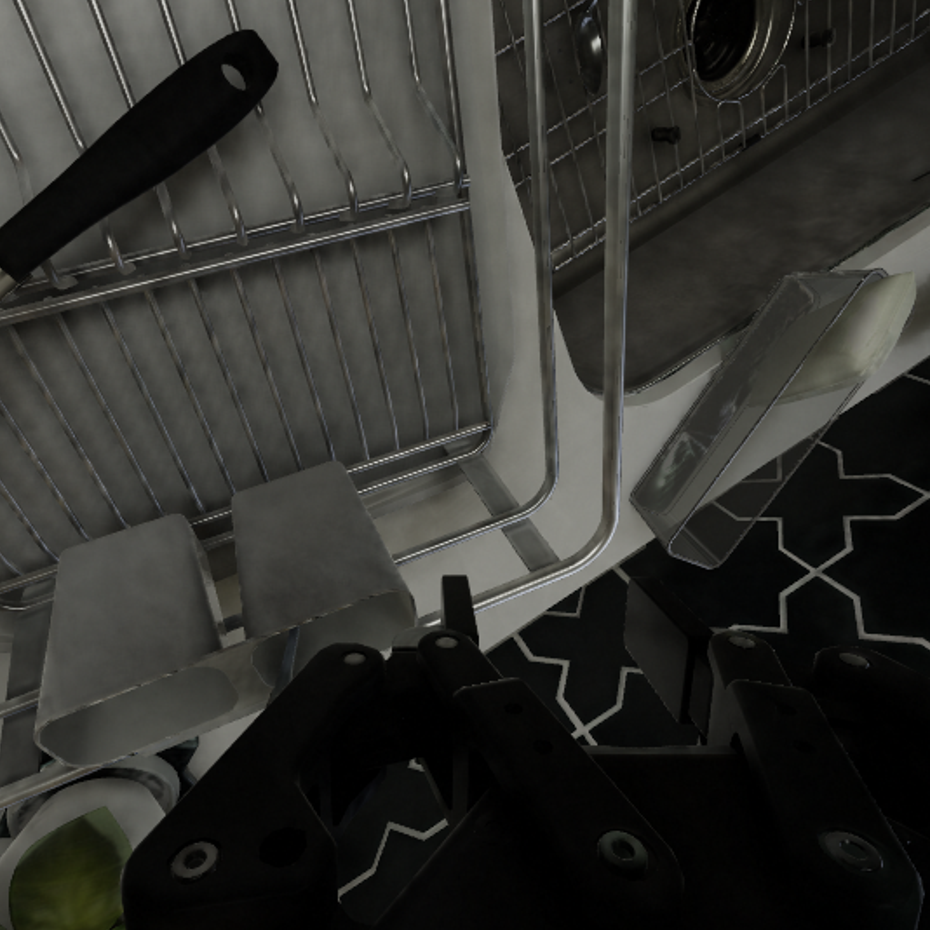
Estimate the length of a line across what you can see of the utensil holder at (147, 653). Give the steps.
True size ~ 14.5 cm
Edge pixels: (43, 673), (391, 557)
Apparent size = sqrt((391 - 43)**2 + (673 - 557)**2) = 367 px
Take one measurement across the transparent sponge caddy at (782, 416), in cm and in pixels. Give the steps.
True size ~ 8.8 cm
Edge pixels: (717, 371), (818, 441)
Apparent size = sqrt((818 - 717)**2 + (441 - 371)**2) = 123 px
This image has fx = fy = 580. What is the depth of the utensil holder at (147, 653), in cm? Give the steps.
Depth = focal length * true size / apparent size = 580 * 14.5 / 367 = 22.9 cm
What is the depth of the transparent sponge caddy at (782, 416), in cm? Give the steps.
Depth = focal length * true size / apparent size = 580 * 8.8 / 123 = 41.5 cm
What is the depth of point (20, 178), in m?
0.216
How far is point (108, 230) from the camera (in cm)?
21.1
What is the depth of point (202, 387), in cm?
30.7
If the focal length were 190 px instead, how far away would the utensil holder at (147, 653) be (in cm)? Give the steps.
Depth = focal length * true size / apparent size = 190 * 14.5 / 367 = 7.5 cm
